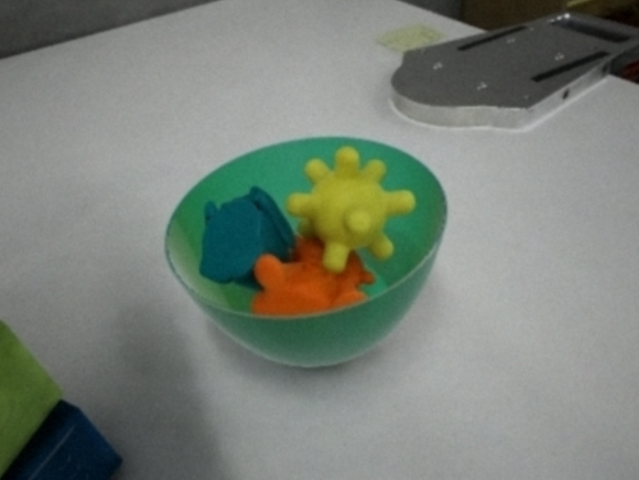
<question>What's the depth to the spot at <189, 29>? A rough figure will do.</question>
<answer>81 cm</answer>
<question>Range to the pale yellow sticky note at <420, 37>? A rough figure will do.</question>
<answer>64 cm</answer>
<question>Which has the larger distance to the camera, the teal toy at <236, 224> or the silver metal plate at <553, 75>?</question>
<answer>the silver metal plate</answer>
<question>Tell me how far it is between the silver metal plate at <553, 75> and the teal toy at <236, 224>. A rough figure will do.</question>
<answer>37 cm</answer>
